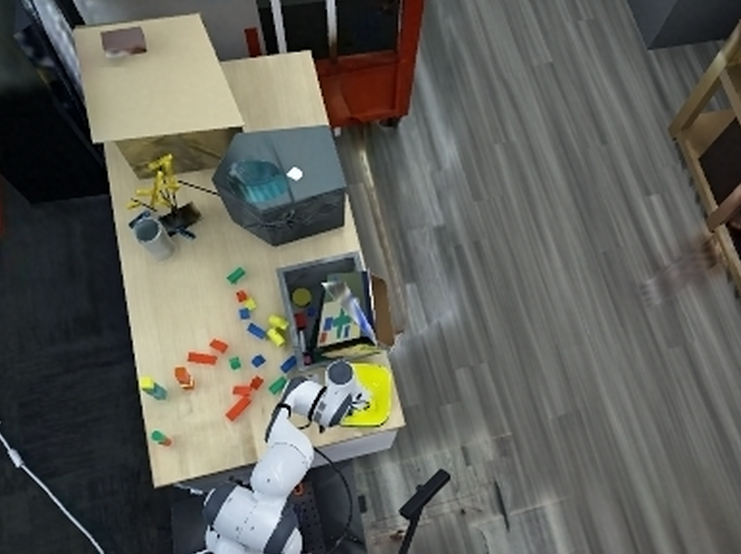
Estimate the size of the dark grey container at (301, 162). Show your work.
True span ≈ 41.3 cm
Edge pixels: (221, 200), (340, 166)
Span in the image = sqrt((340 - 221)^2 + (200 - 166)^2) = 124 px
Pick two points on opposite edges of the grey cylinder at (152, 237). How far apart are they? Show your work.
True span ≈ 15.5 cm
Edge pixels: (139, 221), (169, 257)
Span in the image = sqrt((169 - 139)^2 + (257 - 221)^2) = 47 px
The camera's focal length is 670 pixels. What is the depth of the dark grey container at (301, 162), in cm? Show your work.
Depth = focal length * true span / span in the image = 670 * 41.3 / 124 = 223.2 cm
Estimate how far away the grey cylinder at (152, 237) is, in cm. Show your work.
Depth = focal length * true span / span in the image = 670 * 15.5 / 47 = 221.0 cm
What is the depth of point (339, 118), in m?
3.361
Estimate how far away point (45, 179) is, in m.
3.053
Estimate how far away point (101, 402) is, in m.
2.987
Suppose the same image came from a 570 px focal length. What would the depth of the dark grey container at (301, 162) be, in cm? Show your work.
Depth = focal length * true span / span in the image = 570 * 41.3 / 124 = 189.8 cm
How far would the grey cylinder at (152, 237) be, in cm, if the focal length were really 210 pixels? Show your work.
Depth = focal length * true span / span in the image = 210 * 15.5 / 47 = 69.3 cm
